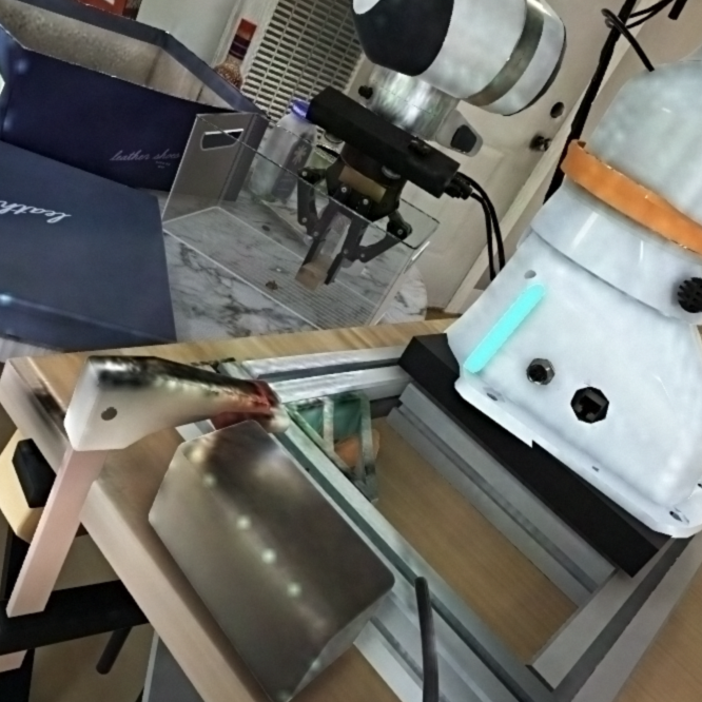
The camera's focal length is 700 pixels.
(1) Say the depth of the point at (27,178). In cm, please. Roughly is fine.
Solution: 61 cm
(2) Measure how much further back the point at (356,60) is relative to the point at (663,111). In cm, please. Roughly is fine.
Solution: 165 cm
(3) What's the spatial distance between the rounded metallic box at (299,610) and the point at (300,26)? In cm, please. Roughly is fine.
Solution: 192 cm
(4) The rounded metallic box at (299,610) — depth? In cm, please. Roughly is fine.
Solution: 27 cm
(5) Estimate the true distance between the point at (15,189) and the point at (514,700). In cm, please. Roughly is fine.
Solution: 53 cm
